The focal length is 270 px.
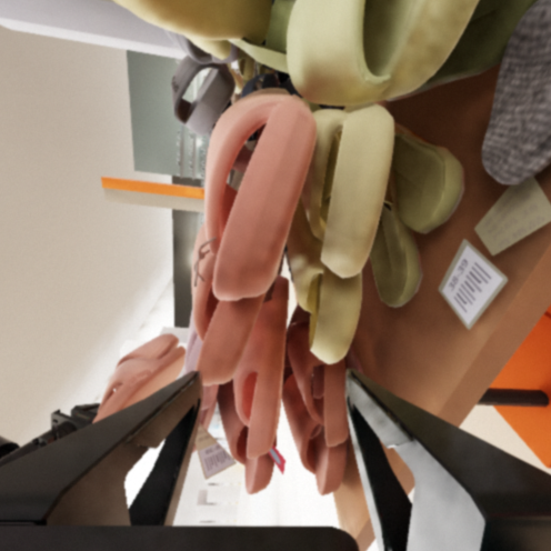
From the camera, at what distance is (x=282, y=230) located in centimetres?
11.1

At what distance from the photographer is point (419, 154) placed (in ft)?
0.704

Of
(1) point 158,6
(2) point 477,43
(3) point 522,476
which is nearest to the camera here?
(3) point 522,476

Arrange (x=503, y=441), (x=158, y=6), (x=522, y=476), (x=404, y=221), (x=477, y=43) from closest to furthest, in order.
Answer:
(x=522, y=476)
(x=158, y=6)
(x=477, y=43)
(x=404, y=221)
(x=503, y=441)

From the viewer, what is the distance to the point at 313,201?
0.183 metres

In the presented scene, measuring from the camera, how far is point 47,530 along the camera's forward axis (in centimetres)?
4.7

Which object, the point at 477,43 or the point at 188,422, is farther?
the point at 477,43

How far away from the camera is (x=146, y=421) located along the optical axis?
0.079 meters

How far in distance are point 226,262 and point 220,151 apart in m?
0.066

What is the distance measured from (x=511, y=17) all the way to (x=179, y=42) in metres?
0.449

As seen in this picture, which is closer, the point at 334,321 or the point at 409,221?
the point at 334,321

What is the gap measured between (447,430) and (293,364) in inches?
12.59

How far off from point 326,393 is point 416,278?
0.157m

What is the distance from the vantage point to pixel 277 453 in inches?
11.86

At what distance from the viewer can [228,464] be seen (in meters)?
0.316

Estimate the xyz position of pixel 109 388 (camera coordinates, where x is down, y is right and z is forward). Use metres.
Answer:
(0.190, -0.284, 0.491)

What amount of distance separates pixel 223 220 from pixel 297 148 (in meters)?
0.102

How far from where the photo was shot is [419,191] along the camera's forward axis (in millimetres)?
215

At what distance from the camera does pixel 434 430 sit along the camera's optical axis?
0.071 metres

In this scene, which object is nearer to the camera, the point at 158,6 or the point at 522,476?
the point at 522,476

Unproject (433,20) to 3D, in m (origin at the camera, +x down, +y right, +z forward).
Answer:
(-0.106, 0.066, 0.101)

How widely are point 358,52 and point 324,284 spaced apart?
13.5 cm

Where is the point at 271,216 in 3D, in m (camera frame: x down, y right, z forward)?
(-0.024, -0.001, 0.106)
